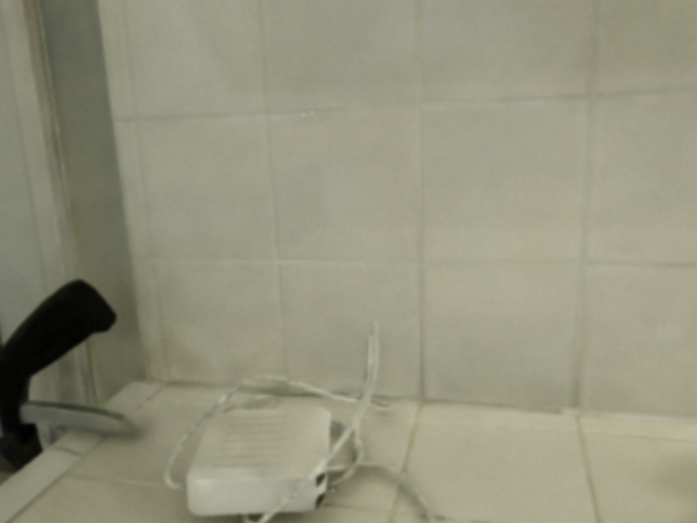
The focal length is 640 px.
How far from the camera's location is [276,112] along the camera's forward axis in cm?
46.3

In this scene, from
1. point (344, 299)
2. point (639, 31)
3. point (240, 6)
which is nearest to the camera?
point (639, 31)

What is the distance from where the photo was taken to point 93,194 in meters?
0.52

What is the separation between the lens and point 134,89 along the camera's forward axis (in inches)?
19.02

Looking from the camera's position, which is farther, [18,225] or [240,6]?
[18,225]

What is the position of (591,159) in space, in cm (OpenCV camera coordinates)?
(15.7, -6.7, 42.4)

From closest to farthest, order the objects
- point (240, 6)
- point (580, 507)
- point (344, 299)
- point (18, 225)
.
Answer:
point (580, 507) < point (240, 6) < point (344, 299) < point (18, 225)

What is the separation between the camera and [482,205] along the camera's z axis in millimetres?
447

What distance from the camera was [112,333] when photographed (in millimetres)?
556

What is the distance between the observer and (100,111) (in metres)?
0.50

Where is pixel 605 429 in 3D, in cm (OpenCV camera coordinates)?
(17.6, 11.5, 44.7)

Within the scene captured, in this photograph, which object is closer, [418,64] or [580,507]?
[580,507]

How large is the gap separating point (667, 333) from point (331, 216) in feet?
0.80

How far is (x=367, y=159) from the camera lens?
0.46 m

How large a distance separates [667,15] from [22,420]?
1.704 ft

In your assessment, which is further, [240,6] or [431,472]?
[240,6]

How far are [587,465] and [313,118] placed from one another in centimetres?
29.3

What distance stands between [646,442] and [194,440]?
307 mm

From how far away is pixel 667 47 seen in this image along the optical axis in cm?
39.8

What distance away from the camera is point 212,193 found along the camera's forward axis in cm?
49.0

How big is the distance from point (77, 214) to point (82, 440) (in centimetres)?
19.1

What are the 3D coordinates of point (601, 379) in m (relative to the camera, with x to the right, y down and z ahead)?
(0.178, 0.084, 0.460)

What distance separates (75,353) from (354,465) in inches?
11.22
